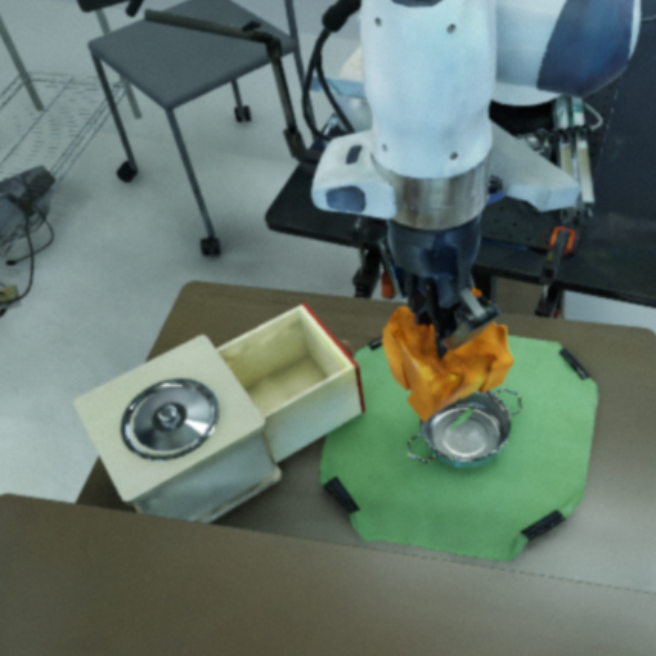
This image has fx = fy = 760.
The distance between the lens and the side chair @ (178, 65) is 77 in.
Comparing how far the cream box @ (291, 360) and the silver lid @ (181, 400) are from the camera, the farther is the cream box.
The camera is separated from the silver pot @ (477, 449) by 33 in.
